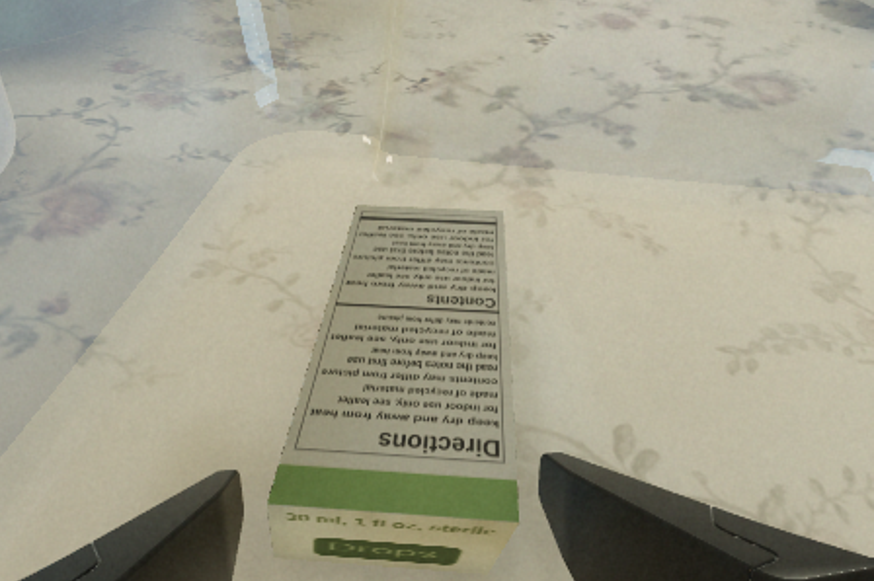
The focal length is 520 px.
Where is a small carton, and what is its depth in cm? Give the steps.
Location: (397, 363)
Opposite edges: (302, 382), (512, 393)
Size in the image = sqrt((512 - 302)^2 + (393 - 382)^2) = 210 px
Actual size ≈ 4.5 cm
Depth = focal length * actual size / size in the image = 520 * 4.5 / 210 = 11.1 cm
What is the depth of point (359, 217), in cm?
15.7
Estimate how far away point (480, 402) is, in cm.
11.0
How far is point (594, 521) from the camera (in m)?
0.086
